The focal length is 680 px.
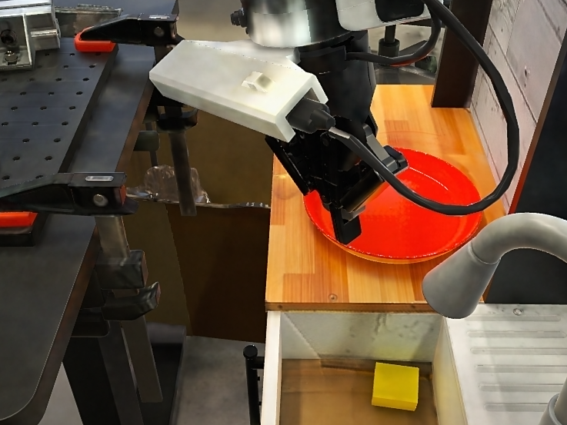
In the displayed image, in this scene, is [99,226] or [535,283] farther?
[535,283]

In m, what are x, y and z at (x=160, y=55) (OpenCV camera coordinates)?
(-0.124, -0.159, 0.688)

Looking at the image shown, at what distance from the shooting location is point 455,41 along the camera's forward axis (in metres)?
0.807

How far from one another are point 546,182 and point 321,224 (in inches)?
9.45

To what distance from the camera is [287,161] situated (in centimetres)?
53.5

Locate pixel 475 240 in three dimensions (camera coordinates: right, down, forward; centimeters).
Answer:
(11.5, 1.7, 40.4)

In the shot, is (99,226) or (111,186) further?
(99,226)

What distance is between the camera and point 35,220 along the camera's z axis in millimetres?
482

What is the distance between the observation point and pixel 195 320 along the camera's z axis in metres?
1.281

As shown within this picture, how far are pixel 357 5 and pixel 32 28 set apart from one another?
0.398 meters

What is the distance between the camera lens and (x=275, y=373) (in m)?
0.570

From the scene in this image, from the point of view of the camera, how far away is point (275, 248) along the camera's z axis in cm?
66.9

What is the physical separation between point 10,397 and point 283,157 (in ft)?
0.858

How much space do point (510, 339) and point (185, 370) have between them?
80.0 centimetres

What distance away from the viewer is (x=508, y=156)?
338 millimetres

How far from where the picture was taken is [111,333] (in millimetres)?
842

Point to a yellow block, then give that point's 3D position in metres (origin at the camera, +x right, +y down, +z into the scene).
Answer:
[392,389], at (0.100, 0.161, 0.617)

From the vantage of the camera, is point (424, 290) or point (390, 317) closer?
point (424, 290)
